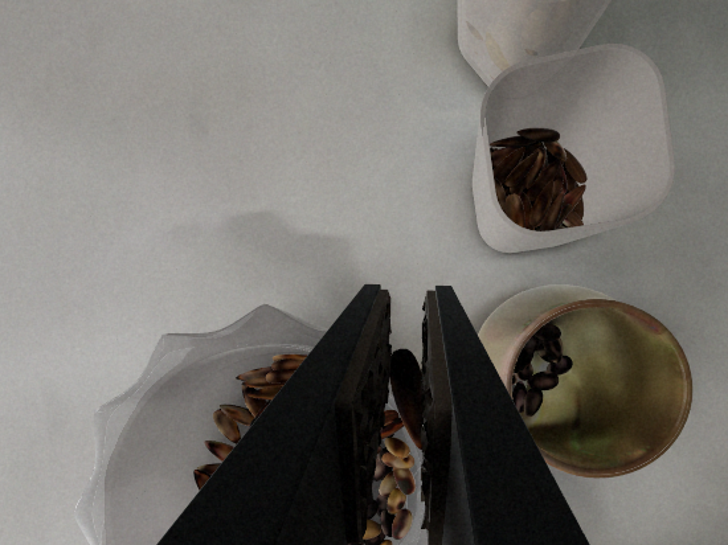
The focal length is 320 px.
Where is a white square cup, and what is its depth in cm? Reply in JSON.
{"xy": [626, 156], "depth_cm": 12.9}
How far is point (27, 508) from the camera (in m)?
0.20
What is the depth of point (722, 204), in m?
0.17
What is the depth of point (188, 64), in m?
0.19
